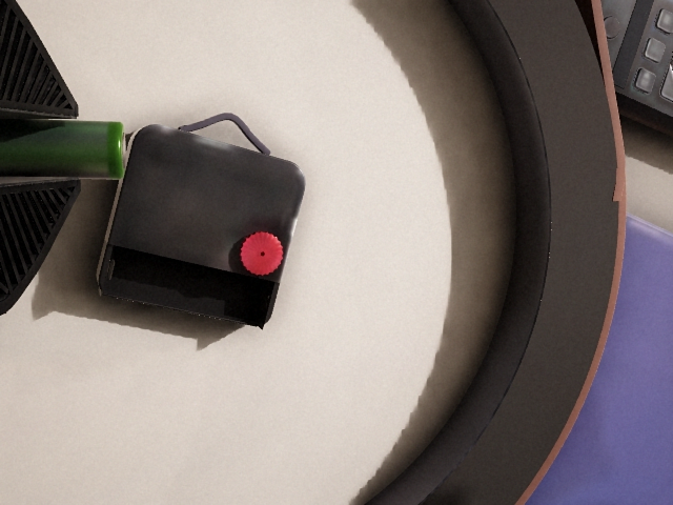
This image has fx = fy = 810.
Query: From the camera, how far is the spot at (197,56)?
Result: 26.7 cm
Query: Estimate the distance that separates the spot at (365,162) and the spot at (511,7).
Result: 7.2 cm
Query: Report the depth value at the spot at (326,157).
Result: 28.5 cm
